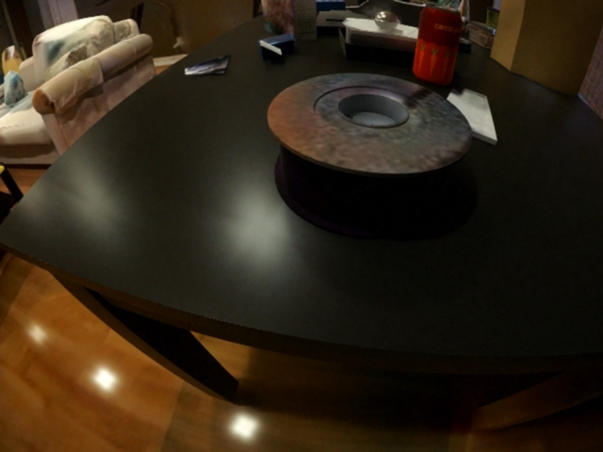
Which is the more distant of the red can seen at (443, 28) and the small blue carton seen at (278, 48)? Answer: The small blue carton is the farther one.
Which lies at a shorter distance from the camera: the point at (601, 357) or the black tray seen at (376, 52)? Answer: The point at (601, 357) is closer to the camera.
Identify whichever of the point at (507, 383) and the point at (434, 180) lies farther from the camera. Answer: The more distant is the point at (507, 383).
Give me the range from the camera to the point at (223, 325). No need to be exact. Answer: Depth: 7 inches.
How far away from the viewer does the point at (163, 182) sit? No need to be exact. Answer: Its depth is about 10 inches.
In this photo, does the point at (474, 305) lie less than 10 inches from the point the shot was taken from? (Y/N) Answer: Y
Distance from the black tray seen at (376, 52) to the red can seen at (443, 28)? No need to be exact. Answer: About 5 inches, straight-line.
